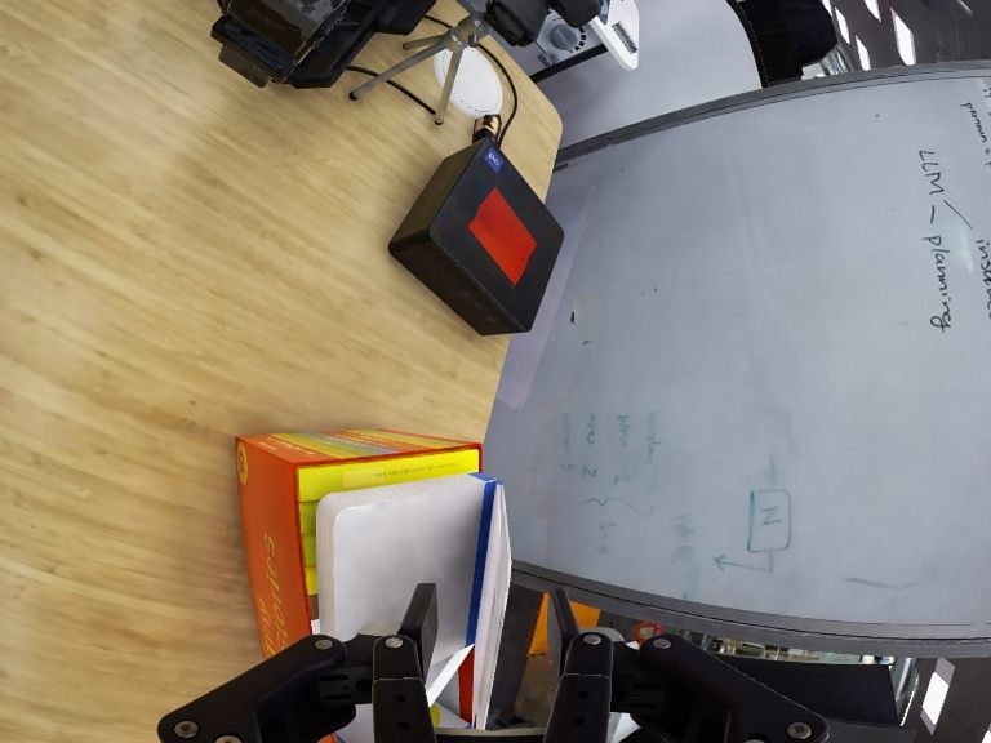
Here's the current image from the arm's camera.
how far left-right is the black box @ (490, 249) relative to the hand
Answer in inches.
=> left 0.1
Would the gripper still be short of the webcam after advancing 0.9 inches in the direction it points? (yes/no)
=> yes
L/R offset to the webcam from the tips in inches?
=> right 0.6
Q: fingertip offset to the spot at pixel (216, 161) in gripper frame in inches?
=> left 6.5, up 8.5, forward 2.0
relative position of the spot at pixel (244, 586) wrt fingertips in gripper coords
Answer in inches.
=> left 5.9, down 1.5, forward 2.7
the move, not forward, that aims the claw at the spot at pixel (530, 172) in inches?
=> right 1.5, up 12.0
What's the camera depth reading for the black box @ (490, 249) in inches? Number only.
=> 12.0
